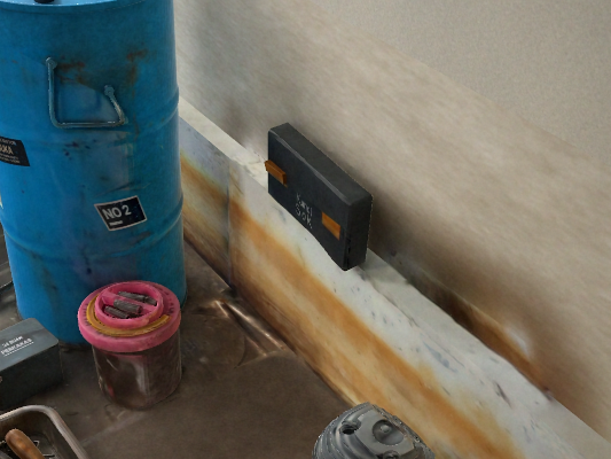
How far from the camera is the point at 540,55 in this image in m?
0.894

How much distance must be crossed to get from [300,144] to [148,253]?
31.1cm

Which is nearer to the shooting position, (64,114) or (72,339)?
(64,114)

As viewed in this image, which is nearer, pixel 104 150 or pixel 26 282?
pixel 104 150

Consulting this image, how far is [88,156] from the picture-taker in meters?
1.267

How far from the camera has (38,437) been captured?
1.292 m

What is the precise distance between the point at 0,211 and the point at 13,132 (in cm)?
19.4

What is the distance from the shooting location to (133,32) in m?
1.209

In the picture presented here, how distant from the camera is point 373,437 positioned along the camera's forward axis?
1.058 m

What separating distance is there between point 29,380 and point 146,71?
0.484 meters

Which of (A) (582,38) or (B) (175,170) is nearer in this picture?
(A) (582,38)

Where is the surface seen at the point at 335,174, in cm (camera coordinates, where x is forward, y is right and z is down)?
(119.7, 3.9, -7.1)

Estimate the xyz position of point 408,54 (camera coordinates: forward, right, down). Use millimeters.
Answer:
(1061, 119, -202)

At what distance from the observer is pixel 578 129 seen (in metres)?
0.881

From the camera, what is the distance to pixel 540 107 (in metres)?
0.914

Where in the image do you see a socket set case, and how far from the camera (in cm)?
(310,196), 123.7 cm

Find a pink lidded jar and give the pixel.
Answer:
(161,380)

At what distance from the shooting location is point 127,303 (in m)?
1.314

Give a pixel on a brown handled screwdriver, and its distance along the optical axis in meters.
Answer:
[25, 448], 1.228 meters

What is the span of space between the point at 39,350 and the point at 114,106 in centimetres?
38.0
